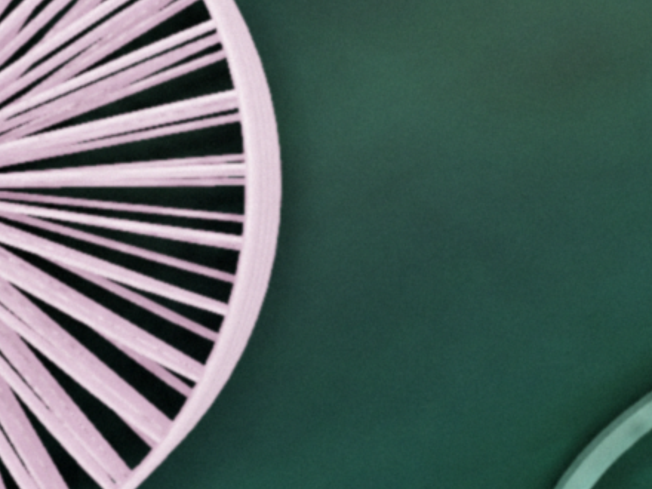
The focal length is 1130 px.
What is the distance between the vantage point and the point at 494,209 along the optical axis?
210mm

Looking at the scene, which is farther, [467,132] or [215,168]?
[467,132]

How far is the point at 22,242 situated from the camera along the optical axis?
0.601 ft

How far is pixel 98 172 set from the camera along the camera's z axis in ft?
0.594

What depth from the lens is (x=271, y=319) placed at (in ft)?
0.703

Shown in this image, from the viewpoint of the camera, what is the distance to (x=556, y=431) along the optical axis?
0.211 metres

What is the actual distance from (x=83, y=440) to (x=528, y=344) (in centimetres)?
8.2

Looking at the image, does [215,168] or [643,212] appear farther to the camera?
[643,212]

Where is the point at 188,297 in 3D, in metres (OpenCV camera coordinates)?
(-0.022, 0.008, 0.182)

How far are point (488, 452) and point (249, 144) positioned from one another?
76mm

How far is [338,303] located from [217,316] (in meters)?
0.023

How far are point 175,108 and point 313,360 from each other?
0.195 ft

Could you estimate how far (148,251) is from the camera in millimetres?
208

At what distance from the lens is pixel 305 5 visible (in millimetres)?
211

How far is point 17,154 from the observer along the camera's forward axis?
192 millimetres

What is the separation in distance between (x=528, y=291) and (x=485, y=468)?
1.34 inches

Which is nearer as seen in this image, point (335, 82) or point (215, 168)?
point (215, 168)

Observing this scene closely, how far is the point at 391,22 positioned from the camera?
210mm

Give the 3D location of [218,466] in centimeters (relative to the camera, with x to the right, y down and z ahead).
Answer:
(-2.1, 4.2, 21.7)

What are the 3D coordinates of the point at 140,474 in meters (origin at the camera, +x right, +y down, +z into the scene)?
(-0.030, 0.037, 0.184)

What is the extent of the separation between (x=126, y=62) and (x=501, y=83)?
0.231 feet
